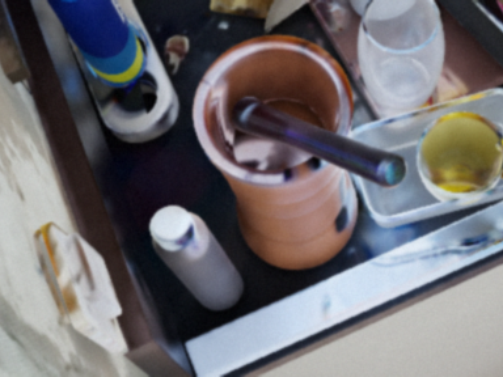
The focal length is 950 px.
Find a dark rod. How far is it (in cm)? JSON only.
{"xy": [364, 165], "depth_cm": 68.1}
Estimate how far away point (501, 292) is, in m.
1.157
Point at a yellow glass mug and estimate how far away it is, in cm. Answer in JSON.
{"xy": [452, 148], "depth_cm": 95.3}
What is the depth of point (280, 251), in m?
0.904
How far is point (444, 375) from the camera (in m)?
1.520
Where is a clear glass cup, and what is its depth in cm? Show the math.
Pixel: (402, 79)
Edge pixels: (357, 56), (443, 56)
Size in the image = 443 - 357 = 86 px
Actual size ≈ 8.0 cm
Depth = focal length * actual size / size in the image = 950 * 8.0 / 86 = 88.4 cm
